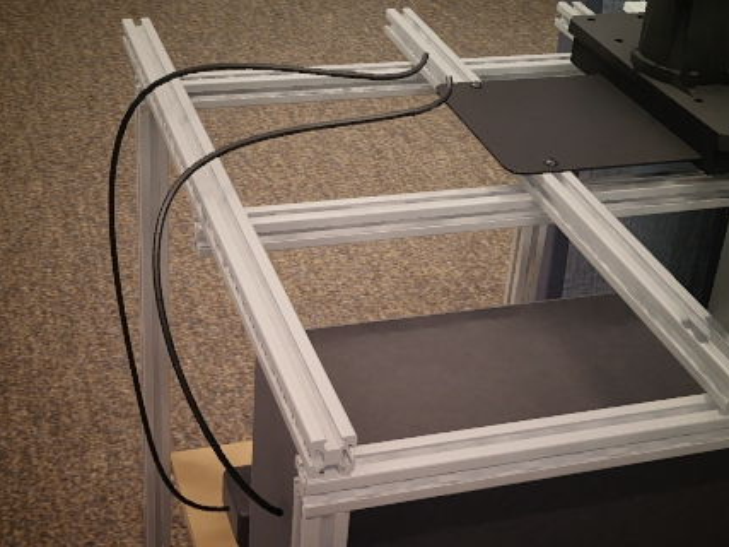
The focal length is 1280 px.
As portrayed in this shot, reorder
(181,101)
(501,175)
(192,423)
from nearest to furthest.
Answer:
(181,101) < (192,423) < (501,175)

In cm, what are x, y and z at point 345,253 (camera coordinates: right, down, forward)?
(-2.4, -2.6, 166.1)

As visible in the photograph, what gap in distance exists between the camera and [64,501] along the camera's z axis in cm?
122.0

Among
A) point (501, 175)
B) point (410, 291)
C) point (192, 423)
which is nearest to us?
point (192, 423)

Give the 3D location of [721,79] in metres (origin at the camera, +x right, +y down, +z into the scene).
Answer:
(0.224, -0.122, 0.798)

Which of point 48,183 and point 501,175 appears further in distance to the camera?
point 501,175

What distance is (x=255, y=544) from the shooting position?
2.549 ft

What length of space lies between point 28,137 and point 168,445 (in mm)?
1001

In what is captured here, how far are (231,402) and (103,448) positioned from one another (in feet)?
0.49

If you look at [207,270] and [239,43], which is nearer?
[207,270]

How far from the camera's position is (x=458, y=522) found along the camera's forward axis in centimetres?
62.6

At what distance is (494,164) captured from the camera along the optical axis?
1.92 m

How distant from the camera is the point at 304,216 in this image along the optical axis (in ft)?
2.32

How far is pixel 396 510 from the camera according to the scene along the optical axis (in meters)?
0.61

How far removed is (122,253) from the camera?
162.0 centimetres

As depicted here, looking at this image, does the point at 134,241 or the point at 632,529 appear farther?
the point at 134,241

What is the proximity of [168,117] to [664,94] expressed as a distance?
302 millimetres

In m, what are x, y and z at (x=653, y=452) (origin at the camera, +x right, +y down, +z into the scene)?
(0.129, 0.080, 0.571)

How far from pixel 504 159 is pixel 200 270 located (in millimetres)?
913

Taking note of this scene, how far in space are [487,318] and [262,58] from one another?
153.9 cm

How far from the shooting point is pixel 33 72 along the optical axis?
2091 millimetres

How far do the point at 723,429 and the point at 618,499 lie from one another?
8.8cm

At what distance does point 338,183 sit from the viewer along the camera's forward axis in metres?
1.83
